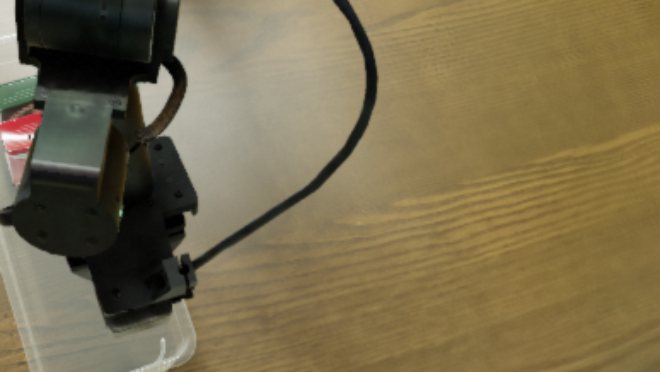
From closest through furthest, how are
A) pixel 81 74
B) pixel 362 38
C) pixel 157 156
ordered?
pixel 362 38, pixel 81 74, pixel 157 156

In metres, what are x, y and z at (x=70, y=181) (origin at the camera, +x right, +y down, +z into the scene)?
(-0.133, -0.002, 0.511)

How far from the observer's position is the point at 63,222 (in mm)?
534

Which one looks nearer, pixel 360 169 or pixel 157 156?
pixel 157 156

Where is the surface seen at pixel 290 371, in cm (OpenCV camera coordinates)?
(-3.6, 16.9, 91.1)

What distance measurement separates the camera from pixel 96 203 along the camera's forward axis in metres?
0.522

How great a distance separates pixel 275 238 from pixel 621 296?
0.349 metres

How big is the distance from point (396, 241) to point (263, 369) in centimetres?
18.2

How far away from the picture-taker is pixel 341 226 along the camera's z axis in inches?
38.18

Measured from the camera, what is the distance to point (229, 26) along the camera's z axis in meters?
1.020

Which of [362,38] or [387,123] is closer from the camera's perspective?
[362,38]

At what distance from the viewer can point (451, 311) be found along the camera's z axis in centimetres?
96.2

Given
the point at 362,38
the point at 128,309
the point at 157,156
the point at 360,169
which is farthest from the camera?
the point at 360,169

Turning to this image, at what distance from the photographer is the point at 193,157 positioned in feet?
3.162

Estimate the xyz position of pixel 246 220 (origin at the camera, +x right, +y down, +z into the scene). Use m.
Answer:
(-0.080, 0.033, 0.952)

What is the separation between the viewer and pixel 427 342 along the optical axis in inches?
37.27

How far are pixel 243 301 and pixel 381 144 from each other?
21.5 centimetres

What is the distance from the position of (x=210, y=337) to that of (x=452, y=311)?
0.233 metres

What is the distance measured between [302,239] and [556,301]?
0.843 ft

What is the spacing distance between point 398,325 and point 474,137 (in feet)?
0.710

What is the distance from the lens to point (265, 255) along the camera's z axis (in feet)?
3.098

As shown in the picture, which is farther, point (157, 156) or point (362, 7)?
point (362, 7)

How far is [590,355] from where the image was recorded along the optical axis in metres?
0.975
